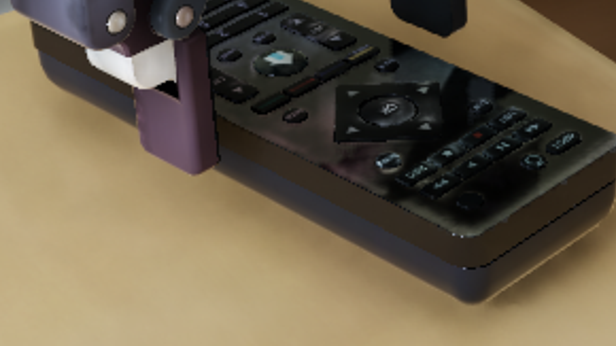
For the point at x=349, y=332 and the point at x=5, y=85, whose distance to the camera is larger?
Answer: point at x=5, y=85
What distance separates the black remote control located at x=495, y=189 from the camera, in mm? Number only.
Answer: 404
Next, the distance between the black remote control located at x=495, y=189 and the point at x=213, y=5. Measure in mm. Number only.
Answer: 115
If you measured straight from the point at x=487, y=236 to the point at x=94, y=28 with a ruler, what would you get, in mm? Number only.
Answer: 93
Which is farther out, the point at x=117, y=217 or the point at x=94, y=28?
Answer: point at x=117, y=217
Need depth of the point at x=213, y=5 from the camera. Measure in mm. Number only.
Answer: 485
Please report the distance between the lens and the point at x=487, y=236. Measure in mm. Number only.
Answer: 392
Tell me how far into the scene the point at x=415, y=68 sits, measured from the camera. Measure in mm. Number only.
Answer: 451
